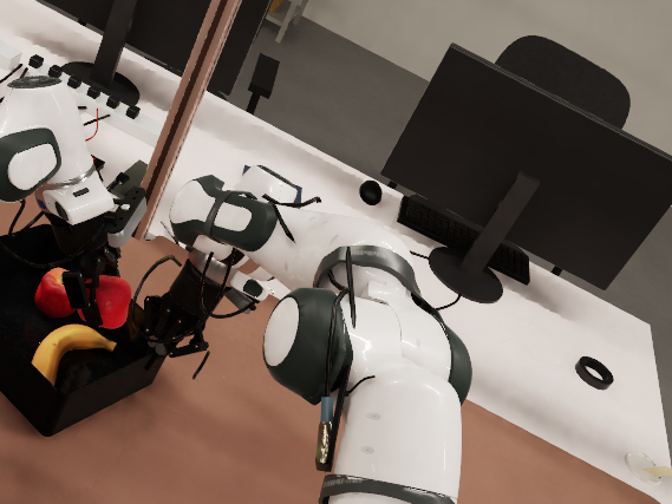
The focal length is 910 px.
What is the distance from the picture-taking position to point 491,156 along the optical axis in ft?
6.846

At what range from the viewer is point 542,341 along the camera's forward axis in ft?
7.039

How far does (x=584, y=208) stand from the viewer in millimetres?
2101

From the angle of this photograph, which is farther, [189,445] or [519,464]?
[519,464]

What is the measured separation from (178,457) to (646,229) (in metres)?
1.235

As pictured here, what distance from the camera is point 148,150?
2058 millimetres

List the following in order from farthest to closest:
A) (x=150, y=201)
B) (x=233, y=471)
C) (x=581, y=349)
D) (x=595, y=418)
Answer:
(x=581, y=349)
(x=595, y=418)
(x=150, y=201)
(x=233, y=471)

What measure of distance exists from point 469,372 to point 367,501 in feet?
0.681

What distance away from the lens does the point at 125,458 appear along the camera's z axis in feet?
4.362

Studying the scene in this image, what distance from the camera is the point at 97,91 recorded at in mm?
2055

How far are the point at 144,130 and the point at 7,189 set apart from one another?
0.978 m

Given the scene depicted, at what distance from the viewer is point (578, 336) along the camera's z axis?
2.238 m

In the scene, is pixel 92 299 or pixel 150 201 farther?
pixel 150 201

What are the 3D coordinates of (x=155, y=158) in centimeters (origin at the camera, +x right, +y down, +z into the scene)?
(-33.0, -17.1, 165.7)

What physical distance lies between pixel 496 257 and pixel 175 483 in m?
1.239

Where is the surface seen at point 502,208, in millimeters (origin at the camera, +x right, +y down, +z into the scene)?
(382, -100, 2118)

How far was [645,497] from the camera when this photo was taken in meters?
1.823
